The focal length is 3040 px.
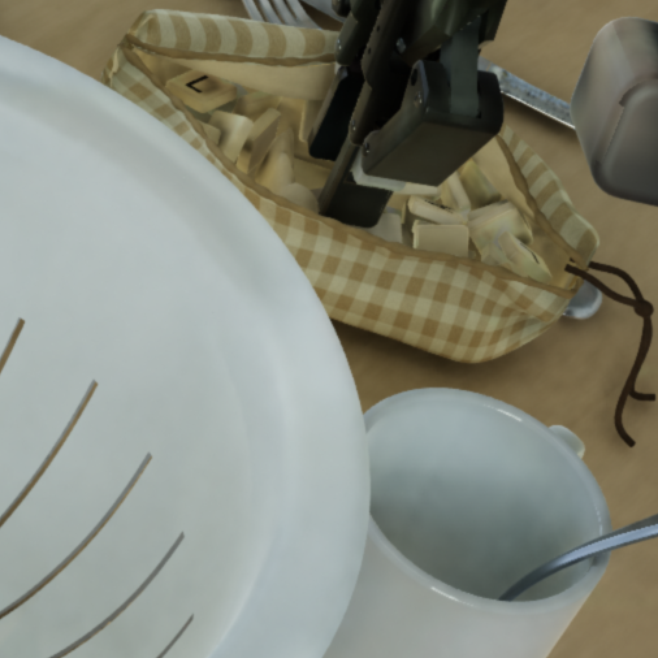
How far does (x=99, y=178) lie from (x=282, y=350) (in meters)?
0.08

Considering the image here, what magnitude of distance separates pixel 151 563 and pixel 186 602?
27 mm

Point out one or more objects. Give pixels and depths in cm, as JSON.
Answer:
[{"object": "white colander", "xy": [186, 307], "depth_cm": 82.5}]

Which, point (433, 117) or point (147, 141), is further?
point (433, 117)

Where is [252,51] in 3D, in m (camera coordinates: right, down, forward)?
(-0.026, -0.097, 1.058)

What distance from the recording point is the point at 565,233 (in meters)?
1.04

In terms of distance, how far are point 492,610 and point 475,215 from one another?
0.831ft

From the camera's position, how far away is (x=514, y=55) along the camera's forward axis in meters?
1.19

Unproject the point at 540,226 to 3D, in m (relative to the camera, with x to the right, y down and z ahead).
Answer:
(0.072, -0.035, 1.043)

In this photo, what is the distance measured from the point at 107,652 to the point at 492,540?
0.14 metres

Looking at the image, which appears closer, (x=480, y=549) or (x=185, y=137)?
(x=480, y=549)

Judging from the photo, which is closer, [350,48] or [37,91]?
[37,91]

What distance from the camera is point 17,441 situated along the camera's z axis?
34.62 inches

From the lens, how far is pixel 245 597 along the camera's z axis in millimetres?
754

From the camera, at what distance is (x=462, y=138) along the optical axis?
96.1 centimetres

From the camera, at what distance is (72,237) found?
84.5 centimetres

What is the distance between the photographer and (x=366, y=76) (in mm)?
994

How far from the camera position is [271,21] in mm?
1144
